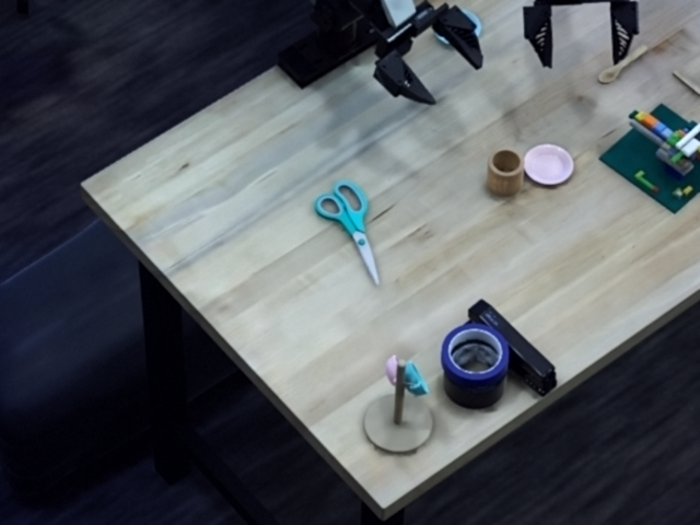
Depth estimate for the surface at [162, 365], please.
A) 4.52m
B) 1.78m
C) 2.84m
A)
In three-dimensional space, how far apart are the black cylinder at pixel [492, 393] and the pink plate at pixel [551, 164]?
A) 1.01m
B) 2.16m
C) 4.63m
D) 0.47m
D)
How far is the black stapler at pixel [521, 353] located from the brown wooden container at pixel [502, 162]?
A) 0.21m
B) 0.38m
C) 0.70m
B)
depth of the surface at [361, 234]
A) 2.73m
B) 4.13m
B)
Guess how far the black cylinder at pixel [492, 393] is from the lens.
A) 12.75m
B) 3.93m
C) 2.18m
D) 7.08m
B)
What depth does the camera see the colourful toy brick model at pixel [664, 166] at?
A) 2.59m
B) 4.22m
B)
